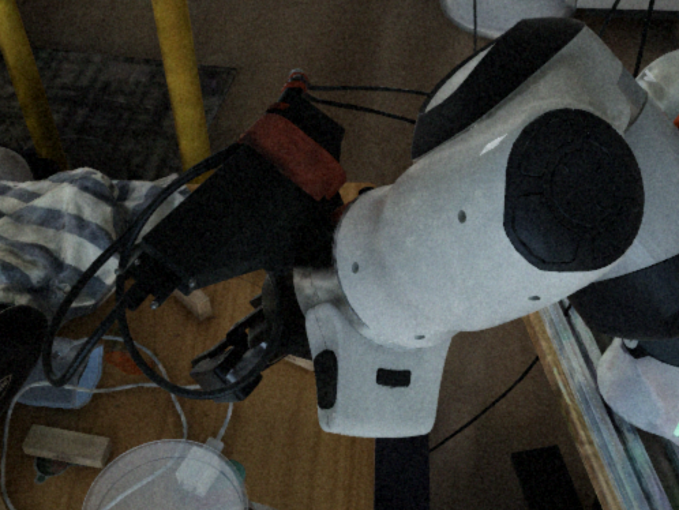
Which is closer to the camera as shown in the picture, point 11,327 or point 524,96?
point 524,96

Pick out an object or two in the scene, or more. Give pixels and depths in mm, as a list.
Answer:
- rectangular block [70, 443]: 848 mm

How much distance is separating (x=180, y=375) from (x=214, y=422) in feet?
0.209

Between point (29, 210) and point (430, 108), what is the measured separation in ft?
1.952

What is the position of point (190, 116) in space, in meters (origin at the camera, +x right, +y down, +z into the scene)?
(-0.299, -0.275, 1.980)

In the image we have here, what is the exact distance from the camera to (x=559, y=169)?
1.357 feet

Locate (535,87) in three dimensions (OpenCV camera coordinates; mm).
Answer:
(89, -76, 466)

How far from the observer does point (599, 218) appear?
418mm

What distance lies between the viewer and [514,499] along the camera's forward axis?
6.082 ft

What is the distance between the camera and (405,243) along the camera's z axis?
451mm

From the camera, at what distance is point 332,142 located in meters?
0.571

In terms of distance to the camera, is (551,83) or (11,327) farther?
(11,327)

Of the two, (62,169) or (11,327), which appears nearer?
(11,327)

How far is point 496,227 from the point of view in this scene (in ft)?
1.347

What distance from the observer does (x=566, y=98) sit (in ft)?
1.465

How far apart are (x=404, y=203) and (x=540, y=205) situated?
0.230 ft

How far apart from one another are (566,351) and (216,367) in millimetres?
699

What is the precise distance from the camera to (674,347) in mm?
1003
